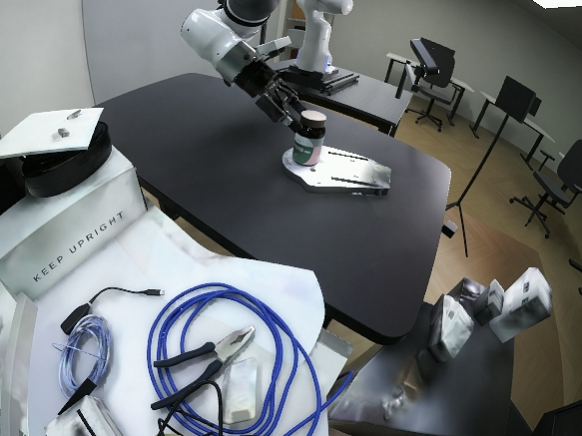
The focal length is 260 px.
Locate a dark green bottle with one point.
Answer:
(307, 156)

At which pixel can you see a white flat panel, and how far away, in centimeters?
(47, 132), 32.2 centimeters

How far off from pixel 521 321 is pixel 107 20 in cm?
238.9

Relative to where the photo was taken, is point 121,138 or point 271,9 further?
point 121,138

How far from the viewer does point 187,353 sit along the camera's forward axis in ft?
0.994

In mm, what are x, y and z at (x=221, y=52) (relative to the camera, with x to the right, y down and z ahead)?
(-135, -323, 430)

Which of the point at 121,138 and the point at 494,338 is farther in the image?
the point at 121,138

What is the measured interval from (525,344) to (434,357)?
1.497 meters

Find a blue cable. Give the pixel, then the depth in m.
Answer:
(273, 317), 0.371 m

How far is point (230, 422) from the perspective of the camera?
0.231m

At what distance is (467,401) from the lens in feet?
1.065

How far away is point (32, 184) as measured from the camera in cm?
30.4

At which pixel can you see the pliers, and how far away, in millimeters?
(226, 345), 328 millimeters

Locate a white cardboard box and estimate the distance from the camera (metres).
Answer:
(59, 229), 0.321 metres

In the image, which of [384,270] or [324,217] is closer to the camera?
[384,270]

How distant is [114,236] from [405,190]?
0.677 m

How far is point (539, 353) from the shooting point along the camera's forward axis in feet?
3.269

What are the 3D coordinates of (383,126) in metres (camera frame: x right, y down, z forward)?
(0.388, -0.388, 1.014)

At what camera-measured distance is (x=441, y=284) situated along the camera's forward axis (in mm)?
1344

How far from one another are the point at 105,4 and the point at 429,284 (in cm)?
269.8

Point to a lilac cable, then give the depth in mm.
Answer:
[100, 370], 256 mm

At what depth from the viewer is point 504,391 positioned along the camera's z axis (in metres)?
0.329

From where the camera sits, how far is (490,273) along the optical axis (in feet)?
4.746
